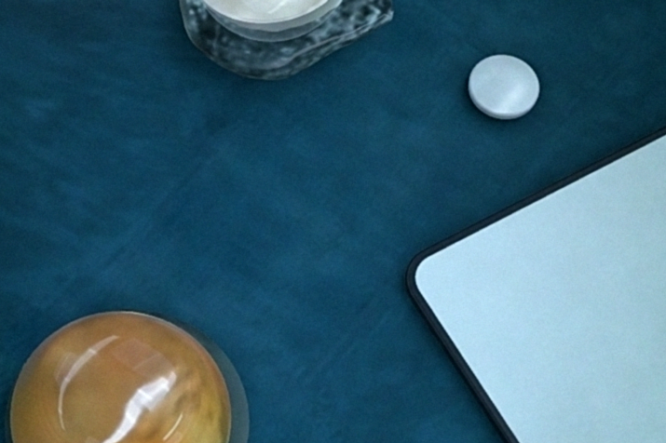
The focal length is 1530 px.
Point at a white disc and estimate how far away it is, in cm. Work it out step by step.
Position in the image: (501, 88)
Edges: (468, 87), (539, 87)
Apparent size = 539 - 468 = 71 px
True size ≈ 3.0 cm
Depth = focal length × true size / apparent size = 1530 × 3.0 / 71 = 64.6 cm
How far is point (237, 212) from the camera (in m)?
0.625
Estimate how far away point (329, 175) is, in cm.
63.4
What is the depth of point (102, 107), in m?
0.640
